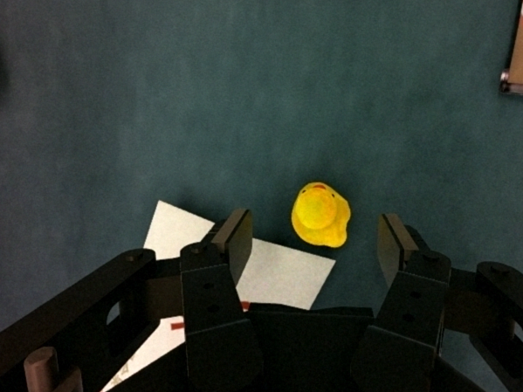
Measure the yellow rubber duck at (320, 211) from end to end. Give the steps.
Actual size ≈ 3.6 cm
Endpoints: (316, 244), (325, 185)
Size in pixels = √((325 − 316)² + (244 − 185)²) = 60 px
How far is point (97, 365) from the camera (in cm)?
8.2
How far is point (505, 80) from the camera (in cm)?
18.6
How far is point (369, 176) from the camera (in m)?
0.207
